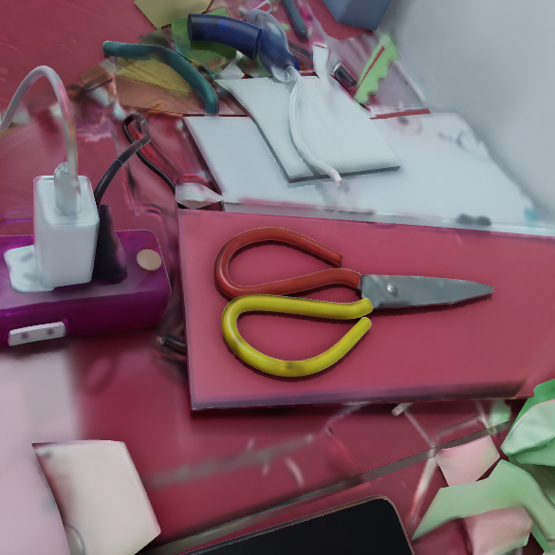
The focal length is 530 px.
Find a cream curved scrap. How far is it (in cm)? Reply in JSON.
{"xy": [102, 513], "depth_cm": 25.5}
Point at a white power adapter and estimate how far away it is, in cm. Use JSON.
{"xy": [64, 235], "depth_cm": 26.7}
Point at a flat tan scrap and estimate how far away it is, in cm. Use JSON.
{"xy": [159, 13], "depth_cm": 56.5}
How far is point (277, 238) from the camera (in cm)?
39.6
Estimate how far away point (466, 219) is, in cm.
50.7
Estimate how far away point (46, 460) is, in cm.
26.1
